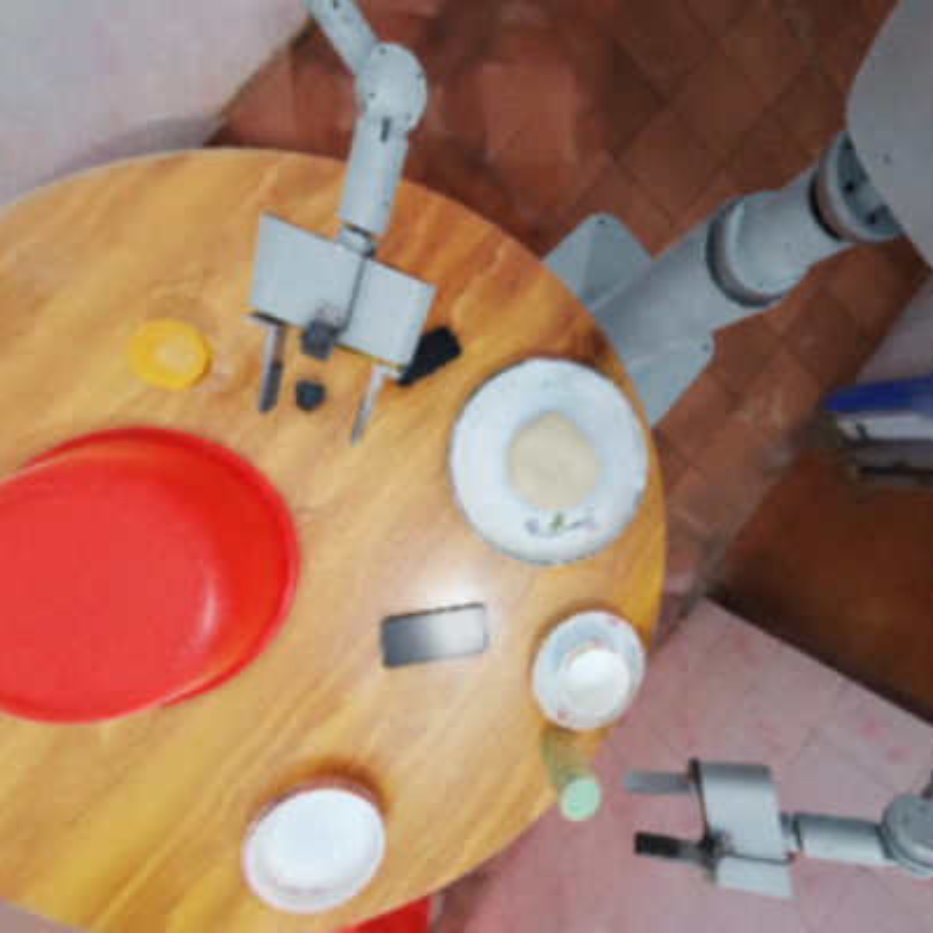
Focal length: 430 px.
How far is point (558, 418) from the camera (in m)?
0.695
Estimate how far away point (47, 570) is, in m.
0.476
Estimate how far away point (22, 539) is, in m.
0.470
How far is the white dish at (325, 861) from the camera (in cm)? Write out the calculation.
Physical span ≈ 18.2 cm
Opposite edges: (287, 797), (340, 903)
Span in pixels = √((340 − 287)² + (903 − 797)²) = 119 px
Depth = focal length × physical span / span in pixels = 430 × 18.2 / 119 = 65.8 cm
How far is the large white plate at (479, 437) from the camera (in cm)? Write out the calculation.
Physical span ≈ 33.8 cm
Opposite edges: (548, 359), (548, 566)
Span in pixels = 566 − 359 = 207 px
Depth = focal length × physical span / span in pixels = 430 × 33.8 / 207 = 70.2 cm
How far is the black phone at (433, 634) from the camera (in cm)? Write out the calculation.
Physical span ≈ 16.9 cm
Opposite edges: (380, 643), (487, 626)
Span in pixels = √((487 − 380)² + (643 − 626)²) = 108 px
Depth = focal length × physical span / span in pixels = 430 × 16.9 / 108 = 67.3 cm
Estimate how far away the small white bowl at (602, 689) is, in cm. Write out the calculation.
Physical span ≈ 11.5 cm
Opposite edges: (560, 679), (629, 679)
Span in pixels = 629 − 560 = 69 px
Depth = focal length × physical span / span in pixels = 430 × 11.5 / 69 = 71.7 cm
